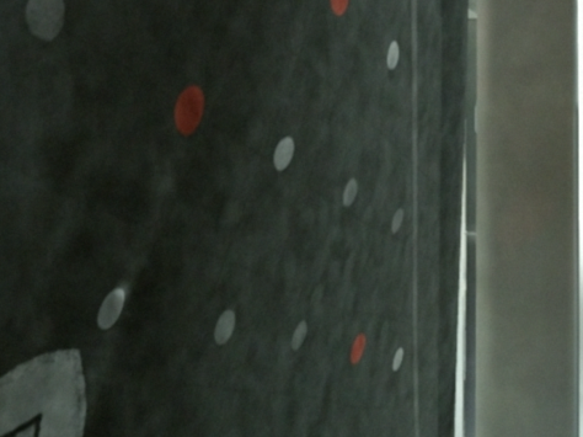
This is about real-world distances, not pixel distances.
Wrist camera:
**Question:** Quick check: how far is point (42, 35) from point (370, 304)? A rough figure will do. Say it as you would aloud.
**Answer:** Nineteen centimetres

**Question:** Need depth of point (6, 203) from the camera. A rough figure will do. Say it as you would aloud.
**Answer:** Sixteen centimetres

**Question:** What is the distance between the camera and point (62, 410)? A rough figure will do. Say it as you would aloud.
**Answer:** Eighteen centimetres

**Question:** How far away from the viewer does point (294, 17) sit? A rough figure will do. Say it as you would aloud.
**Answer:** Twenty-two centimetres

**Question:** Looking at this photo, is point (277, 176) farther from the camera than point (370, 304)? Answer yes or no.
**Answer:** No

**Question:** the depth at point (94, 137)? A rough figure will do. Say it as you would aloud.
**Answer:** Seventeen centimetres

